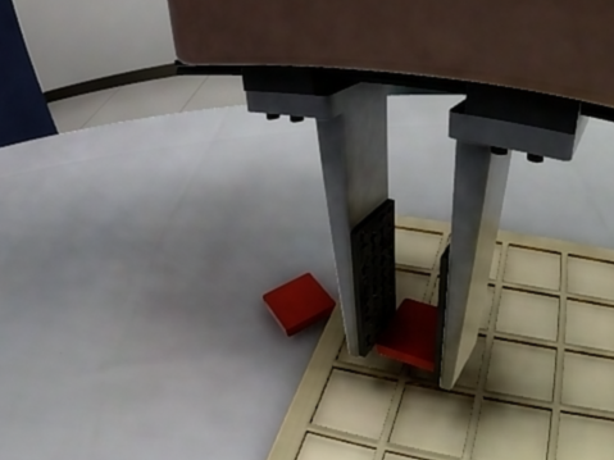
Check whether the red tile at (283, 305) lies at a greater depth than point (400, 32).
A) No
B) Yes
B

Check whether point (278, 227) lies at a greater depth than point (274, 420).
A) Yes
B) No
A

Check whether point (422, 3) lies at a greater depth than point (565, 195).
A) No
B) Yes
A

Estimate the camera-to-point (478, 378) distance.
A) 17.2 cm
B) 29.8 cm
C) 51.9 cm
A

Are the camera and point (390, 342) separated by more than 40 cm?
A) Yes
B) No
B

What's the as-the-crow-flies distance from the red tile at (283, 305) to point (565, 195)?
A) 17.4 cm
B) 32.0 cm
A

